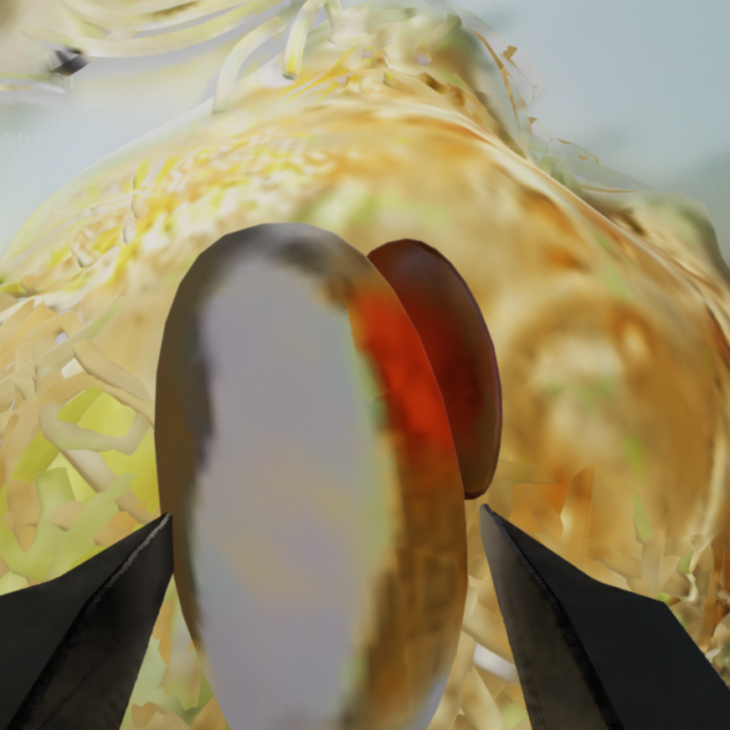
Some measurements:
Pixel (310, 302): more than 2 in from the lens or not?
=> Yes.
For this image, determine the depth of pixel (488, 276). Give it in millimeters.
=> 123 mm.
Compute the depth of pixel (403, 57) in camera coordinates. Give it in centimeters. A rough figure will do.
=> 20 cm.
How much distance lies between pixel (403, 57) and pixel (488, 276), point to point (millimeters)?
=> 110 mm.
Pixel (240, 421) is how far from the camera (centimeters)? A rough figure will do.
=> 9 cm.
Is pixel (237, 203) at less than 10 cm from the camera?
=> No.
